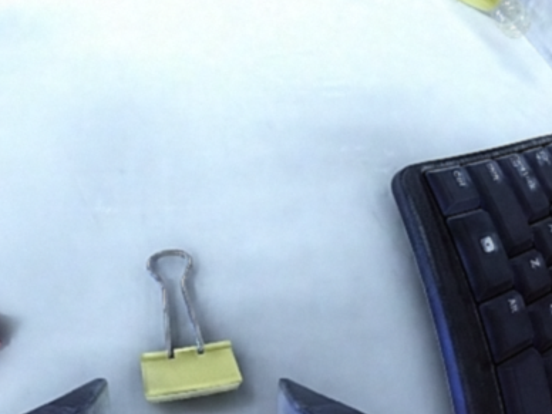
the yellow clip at x=172, y=379 distance to camera: 9.7 cm
distance from the yellow clip at x=172, y=379 to the spot at x=492, y=191: 13.0 cm
true distance the spot at x=209, y=268 to the spot at x=204, y=202: 2.5 cm
